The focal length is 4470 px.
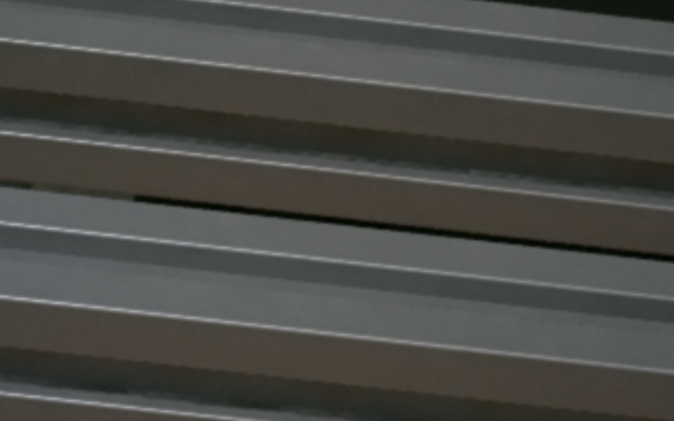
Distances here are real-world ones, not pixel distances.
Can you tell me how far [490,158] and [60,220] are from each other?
0.092 meters

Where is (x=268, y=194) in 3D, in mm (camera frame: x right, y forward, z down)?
(-12, 785, -3)

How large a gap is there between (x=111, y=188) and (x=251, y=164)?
0.083ft

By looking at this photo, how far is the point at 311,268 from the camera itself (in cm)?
72.8

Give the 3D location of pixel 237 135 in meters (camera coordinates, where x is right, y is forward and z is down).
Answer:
(-0.018, 0.784, -0.013)

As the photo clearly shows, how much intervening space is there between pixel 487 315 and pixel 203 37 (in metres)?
0.087

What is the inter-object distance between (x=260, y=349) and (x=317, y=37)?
0.300 ft

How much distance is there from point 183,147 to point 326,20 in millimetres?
34

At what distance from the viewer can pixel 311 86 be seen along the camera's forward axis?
0.771 metres

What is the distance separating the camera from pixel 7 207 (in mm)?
729

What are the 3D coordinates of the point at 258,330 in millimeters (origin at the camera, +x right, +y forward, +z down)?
(-13, 712, 19)

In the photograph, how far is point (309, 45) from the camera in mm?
777

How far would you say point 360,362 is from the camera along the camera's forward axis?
71.5 cm

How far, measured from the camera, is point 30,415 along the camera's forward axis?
72.3cm

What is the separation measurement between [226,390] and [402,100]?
0.073 m

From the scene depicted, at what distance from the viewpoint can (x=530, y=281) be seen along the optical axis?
72.9 centimetres

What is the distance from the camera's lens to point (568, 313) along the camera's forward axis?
0.731 m

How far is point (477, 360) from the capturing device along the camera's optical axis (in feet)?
2.341
